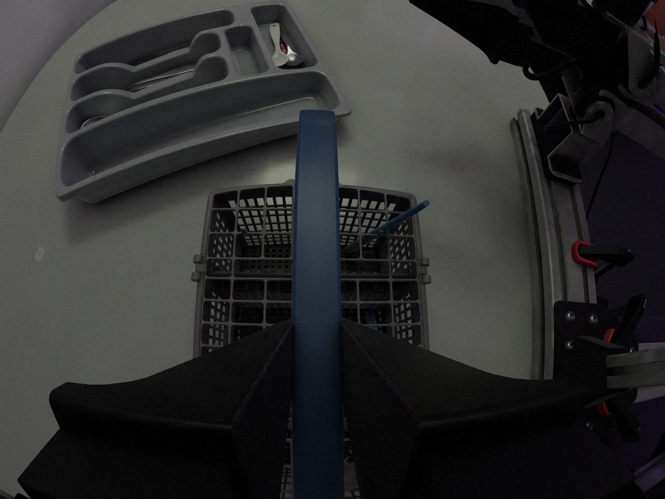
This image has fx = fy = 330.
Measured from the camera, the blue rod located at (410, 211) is 168 mm away.
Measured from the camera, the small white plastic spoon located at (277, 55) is 424 mm away.
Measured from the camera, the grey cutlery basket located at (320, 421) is 92 mm away.
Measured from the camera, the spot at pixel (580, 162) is 337 mm away.
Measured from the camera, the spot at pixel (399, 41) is 472 mm away.
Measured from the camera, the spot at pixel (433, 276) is 343 mm away.
